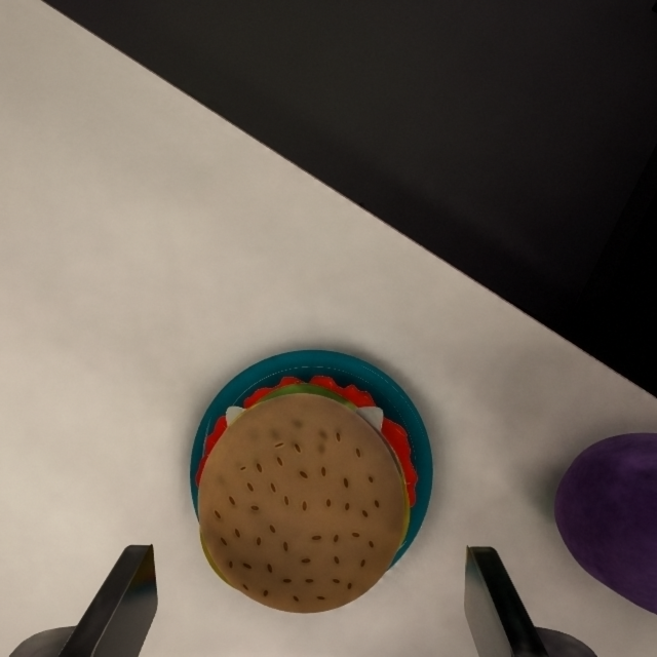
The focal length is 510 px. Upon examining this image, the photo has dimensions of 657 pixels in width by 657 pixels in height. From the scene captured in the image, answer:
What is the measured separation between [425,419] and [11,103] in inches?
9.36

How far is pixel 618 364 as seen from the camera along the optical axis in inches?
37.54

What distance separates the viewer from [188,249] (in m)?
0.23

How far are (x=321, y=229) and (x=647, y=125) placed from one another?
44.64 inches

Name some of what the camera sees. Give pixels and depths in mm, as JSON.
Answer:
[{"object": "toy hamburger", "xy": [332, 478], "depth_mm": 149}]

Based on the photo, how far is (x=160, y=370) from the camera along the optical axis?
0.22 meters

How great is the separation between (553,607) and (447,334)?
12.2cm

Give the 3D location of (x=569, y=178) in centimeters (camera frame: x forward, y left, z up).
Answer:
(104.7, -49.5, 30.9)

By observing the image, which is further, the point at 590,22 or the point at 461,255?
the point at 590,22

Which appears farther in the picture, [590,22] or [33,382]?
[590,22]

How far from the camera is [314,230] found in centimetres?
23.1

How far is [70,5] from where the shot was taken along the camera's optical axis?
107.5cm

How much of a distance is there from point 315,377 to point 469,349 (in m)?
0.07

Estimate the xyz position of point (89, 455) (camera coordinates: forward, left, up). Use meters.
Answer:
(0.217, 0.102, -0.054)

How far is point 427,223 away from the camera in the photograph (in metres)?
1.03

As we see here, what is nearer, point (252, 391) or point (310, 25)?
point (252, 391)

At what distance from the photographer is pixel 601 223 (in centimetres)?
103.7

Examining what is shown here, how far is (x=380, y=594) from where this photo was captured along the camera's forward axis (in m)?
0.21
